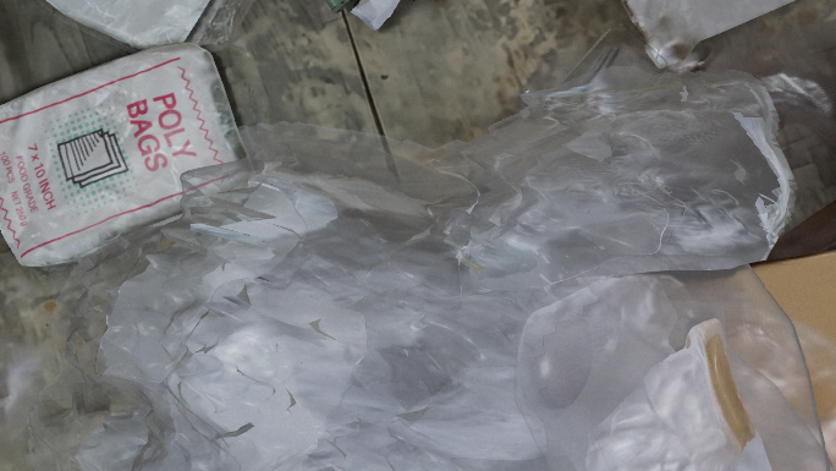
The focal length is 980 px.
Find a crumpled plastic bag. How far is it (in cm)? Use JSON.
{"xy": [540, 251], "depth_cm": 86.4}
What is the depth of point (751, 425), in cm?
74.6
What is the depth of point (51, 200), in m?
0.965
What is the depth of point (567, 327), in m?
0.776
